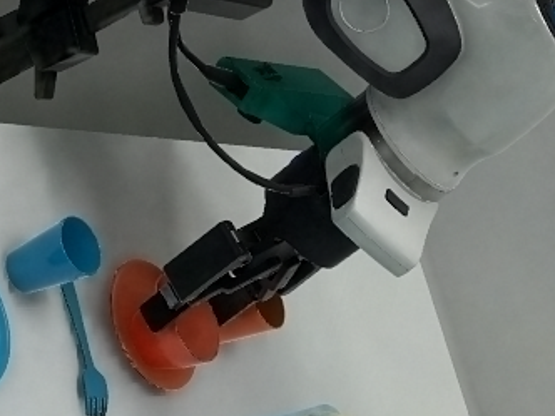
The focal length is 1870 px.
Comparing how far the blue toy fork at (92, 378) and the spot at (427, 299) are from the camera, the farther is the spot at (427, 299).
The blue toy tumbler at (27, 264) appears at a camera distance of 4 ft.
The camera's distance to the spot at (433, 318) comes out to 6 ft.
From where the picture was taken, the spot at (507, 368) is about 6 ft away.
